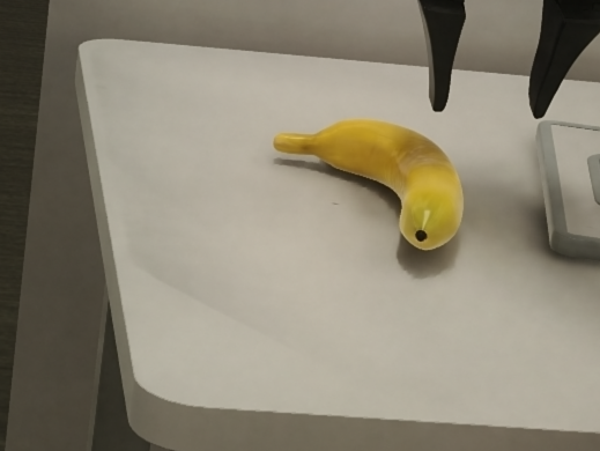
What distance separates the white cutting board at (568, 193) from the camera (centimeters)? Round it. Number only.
140

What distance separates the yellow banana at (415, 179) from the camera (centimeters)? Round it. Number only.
132

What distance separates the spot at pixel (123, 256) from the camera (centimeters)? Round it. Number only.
124

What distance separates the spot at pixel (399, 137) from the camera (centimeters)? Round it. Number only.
139

